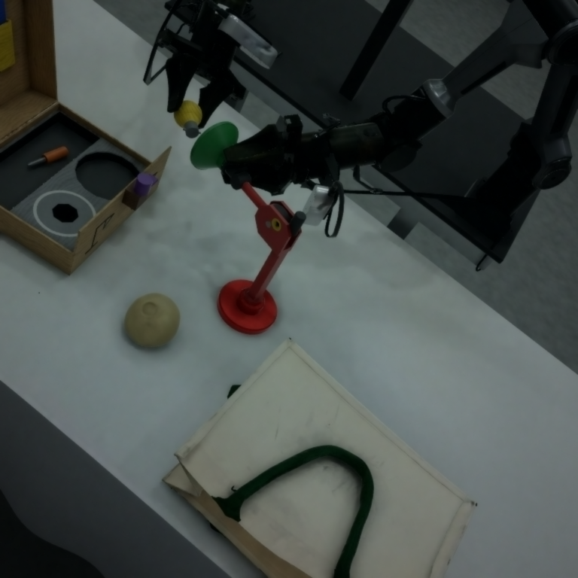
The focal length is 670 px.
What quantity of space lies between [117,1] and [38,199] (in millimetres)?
1944

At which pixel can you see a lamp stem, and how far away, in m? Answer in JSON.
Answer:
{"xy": [272, 218], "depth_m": 0.835}

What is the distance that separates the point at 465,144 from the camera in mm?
1312

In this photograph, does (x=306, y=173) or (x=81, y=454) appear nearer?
(x=81, y=454)

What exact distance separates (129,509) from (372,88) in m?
0.90

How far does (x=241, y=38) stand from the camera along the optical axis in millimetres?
862

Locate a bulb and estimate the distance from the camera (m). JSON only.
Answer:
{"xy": [182, 117], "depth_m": 0.888}

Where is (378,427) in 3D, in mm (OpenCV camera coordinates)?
(112, 171, 835)

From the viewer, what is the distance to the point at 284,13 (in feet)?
4.37

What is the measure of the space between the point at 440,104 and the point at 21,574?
1.17 meters

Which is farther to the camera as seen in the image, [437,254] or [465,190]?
[437,254]

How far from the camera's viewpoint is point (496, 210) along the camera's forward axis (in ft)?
3.49

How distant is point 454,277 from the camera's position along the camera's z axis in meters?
2.38

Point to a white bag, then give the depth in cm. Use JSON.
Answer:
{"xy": [259, 468], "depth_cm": 75.3}

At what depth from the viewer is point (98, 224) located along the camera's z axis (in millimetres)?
860

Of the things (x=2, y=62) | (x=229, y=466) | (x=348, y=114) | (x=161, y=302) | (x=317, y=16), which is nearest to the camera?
(x=229, y=466)

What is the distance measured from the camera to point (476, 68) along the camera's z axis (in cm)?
84.7

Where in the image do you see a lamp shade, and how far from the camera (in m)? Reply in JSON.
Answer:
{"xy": [208, 144], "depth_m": 0.854}

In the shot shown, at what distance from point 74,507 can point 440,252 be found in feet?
6.06

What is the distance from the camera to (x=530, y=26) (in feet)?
2.67

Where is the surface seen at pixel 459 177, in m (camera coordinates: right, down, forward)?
(0.312, -0.203, 1.234)

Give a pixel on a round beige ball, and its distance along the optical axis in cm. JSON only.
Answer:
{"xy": [145, 317], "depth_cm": 83.2}
